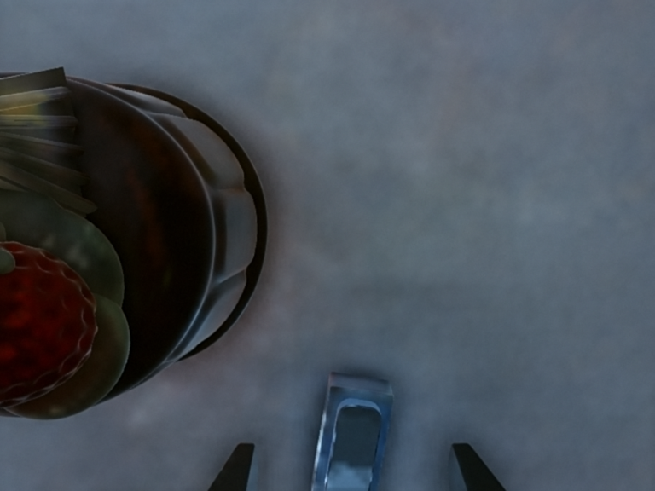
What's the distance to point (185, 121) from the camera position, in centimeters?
Somewhere near 9.1 cm.
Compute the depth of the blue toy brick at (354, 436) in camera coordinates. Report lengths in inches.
It's about 4.8 in away.
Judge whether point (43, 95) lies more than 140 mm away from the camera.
Nope.
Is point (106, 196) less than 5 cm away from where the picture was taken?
Nope.
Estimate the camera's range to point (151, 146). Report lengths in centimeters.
7.1 cm, roughly.
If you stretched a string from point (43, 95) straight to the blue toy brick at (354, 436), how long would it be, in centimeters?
Looks like 9.6 cm.
